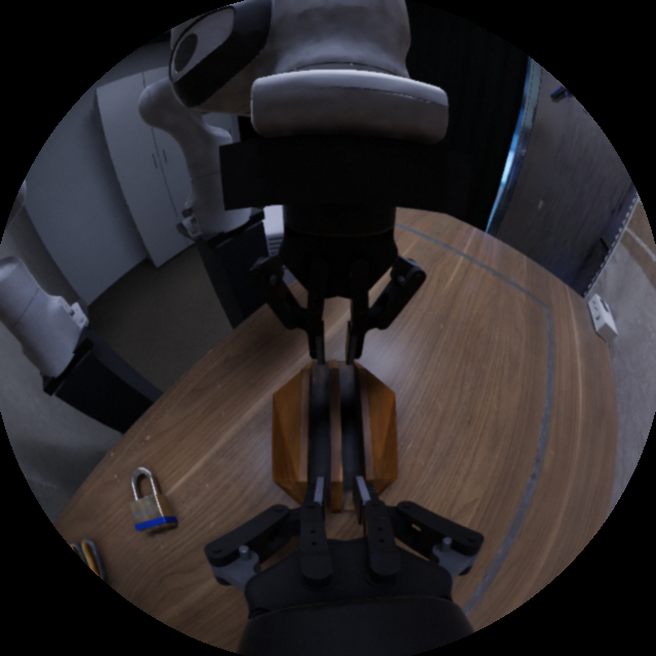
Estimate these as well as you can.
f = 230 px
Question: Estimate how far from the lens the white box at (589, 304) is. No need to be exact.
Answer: 37 centimeters from the camera.

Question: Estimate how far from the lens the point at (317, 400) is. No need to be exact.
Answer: 25 centimeters from the camera.

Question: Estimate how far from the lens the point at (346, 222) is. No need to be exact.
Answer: 11 centimeters from the camera.

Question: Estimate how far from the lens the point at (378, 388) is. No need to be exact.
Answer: 22 centimeters from the camera.

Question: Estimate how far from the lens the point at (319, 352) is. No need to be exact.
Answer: 20 centimeters from the camera.

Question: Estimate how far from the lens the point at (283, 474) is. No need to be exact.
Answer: 18 centimeters from the camera.

